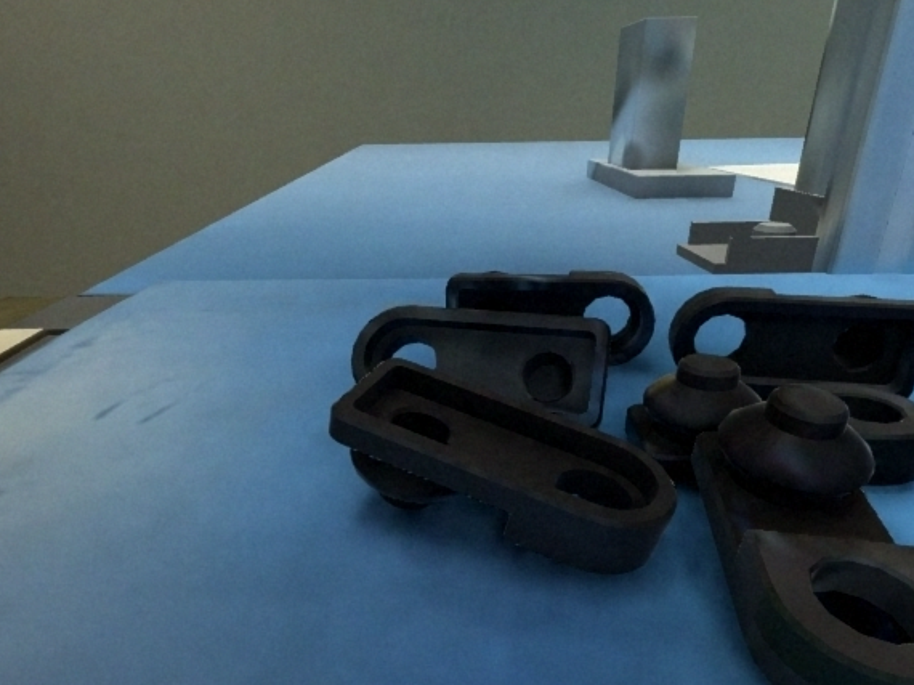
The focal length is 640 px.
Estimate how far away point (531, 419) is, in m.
0.093
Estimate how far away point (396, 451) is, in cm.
8.3
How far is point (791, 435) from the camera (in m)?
0.080
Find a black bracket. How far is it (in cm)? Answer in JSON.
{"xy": [493, 433], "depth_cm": 9.4}
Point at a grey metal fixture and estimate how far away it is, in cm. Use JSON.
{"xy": [655, 161], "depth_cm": 44.4}
